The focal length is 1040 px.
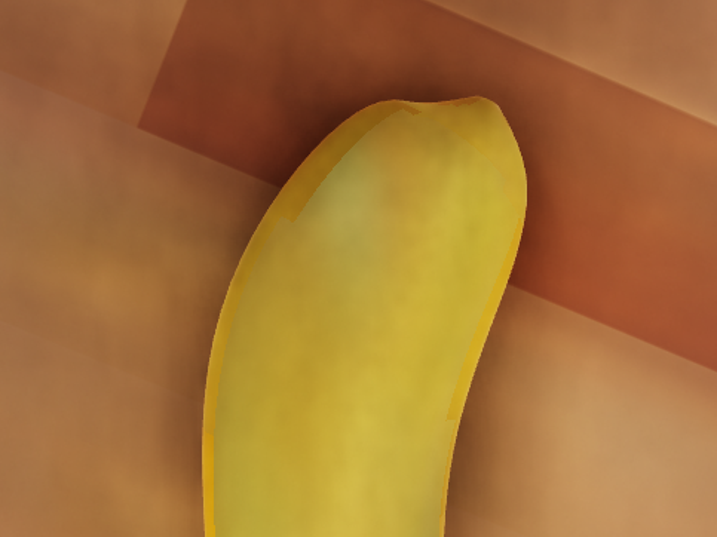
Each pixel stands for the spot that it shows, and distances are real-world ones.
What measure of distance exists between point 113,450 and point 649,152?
83 millimetres

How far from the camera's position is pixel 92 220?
0.458 ft

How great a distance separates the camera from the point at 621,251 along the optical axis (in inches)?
5.55

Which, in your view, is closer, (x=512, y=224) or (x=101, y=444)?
(x=512, y=224)

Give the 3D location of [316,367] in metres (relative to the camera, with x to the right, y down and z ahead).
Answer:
(-0.005, 0.011, 0.112)

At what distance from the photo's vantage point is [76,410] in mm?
142

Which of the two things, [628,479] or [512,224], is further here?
[628,479]

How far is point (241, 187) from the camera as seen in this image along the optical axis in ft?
0.457

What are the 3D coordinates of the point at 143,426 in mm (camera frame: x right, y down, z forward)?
(-30, 22, 142)

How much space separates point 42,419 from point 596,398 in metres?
0.076

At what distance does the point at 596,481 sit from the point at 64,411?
0.074m

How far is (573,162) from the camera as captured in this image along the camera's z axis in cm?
14.0

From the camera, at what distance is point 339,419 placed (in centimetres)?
11.3

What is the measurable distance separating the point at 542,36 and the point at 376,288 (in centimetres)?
4.8

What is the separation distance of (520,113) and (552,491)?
0.171 ft

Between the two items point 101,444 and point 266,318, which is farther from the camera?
point 101,444

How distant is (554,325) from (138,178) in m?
0.060

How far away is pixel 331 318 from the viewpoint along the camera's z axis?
4.41 inches

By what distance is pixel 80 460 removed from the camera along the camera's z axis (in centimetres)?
14.2

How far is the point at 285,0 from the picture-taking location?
0.137m

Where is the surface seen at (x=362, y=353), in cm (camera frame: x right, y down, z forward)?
(0.0, 0.9, 11.2)
